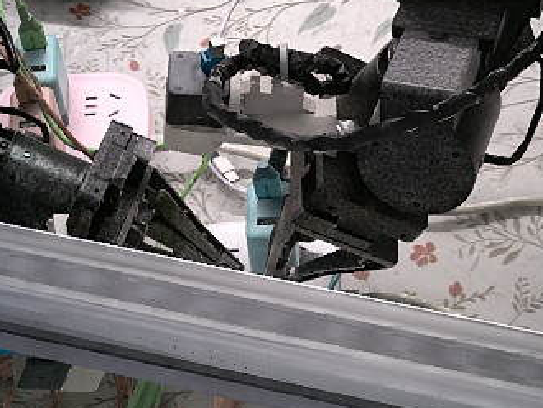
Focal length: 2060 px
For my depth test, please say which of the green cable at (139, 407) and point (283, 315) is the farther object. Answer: the green cable at (139, 407)
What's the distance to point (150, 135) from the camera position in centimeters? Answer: around 125.4 centimeters
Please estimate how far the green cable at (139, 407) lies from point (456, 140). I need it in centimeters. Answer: around 29.8 centimeters
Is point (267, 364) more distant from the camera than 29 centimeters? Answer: yes
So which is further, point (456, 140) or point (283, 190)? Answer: point (283, 190)
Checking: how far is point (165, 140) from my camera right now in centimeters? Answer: around 106.6 centimeters
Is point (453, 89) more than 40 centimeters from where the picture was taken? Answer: yes
